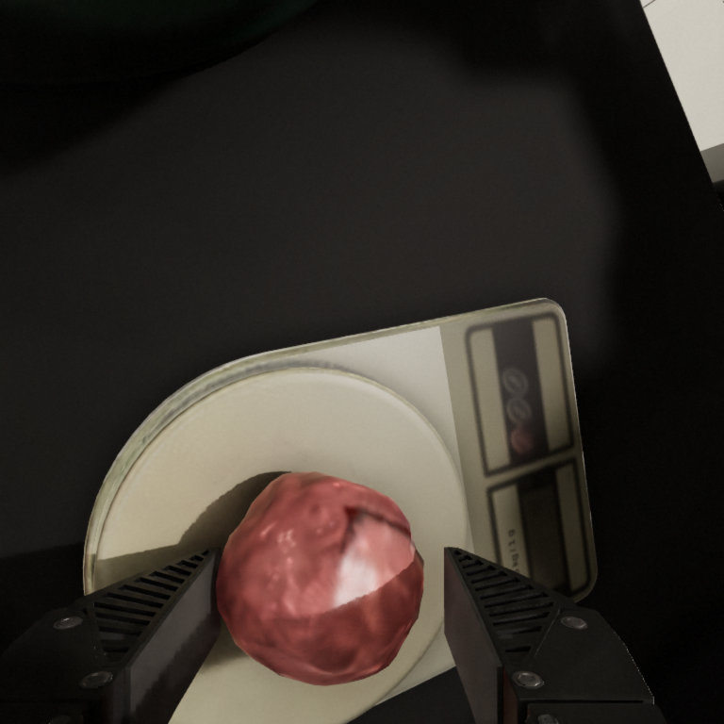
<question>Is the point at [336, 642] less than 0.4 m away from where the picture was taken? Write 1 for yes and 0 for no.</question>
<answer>1</answer>
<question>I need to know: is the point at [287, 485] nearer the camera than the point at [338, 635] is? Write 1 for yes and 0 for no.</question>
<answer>0</answer>
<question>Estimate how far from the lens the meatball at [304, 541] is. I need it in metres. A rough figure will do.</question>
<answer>0.15</answer>
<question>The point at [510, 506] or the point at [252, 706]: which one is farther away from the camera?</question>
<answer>point at [510, 506]</answer>
